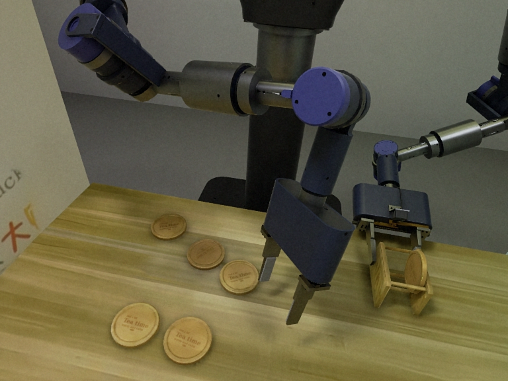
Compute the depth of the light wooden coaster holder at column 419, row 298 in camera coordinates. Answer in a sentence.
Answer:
The light wooden coaster holder at column 419, row 298 sits about 56.9 centimeters away.
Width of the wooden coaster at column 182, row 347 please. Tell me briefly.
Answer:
The wooden coaster at column 182, row 347: about 7.6 centimeters.
